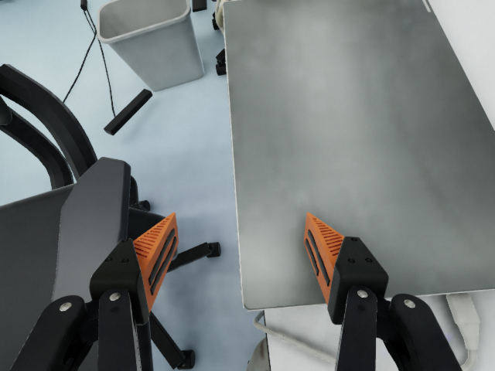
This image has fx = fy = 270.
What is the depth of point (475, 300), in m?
0.20
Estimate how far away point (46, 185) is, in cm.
127.5
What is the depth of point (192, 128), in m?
1.26
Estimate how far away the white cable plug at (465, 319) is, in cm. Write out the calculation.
Physical size ≈ 1.5 cm
Edge pixels: (456, 323), (477, 316)
Size in the image = √((477 − 456)² + (323 − 316)²) = 22 px
Depth = focal length × physical size / size in the image = 270 × 1.5 / 22 = 18.4 cm
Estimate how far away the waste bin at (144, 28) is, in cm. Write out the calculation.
Physical size ≈ 34.1 cm
Edge pixels: (113, 50), (194, 33)
Size in the image = √((194 − 113)² + (50 − 33)²) = 83 px
Depth = focal length × physical size / size in the image = 270 × 34.1 / 83 = 110.9 cm
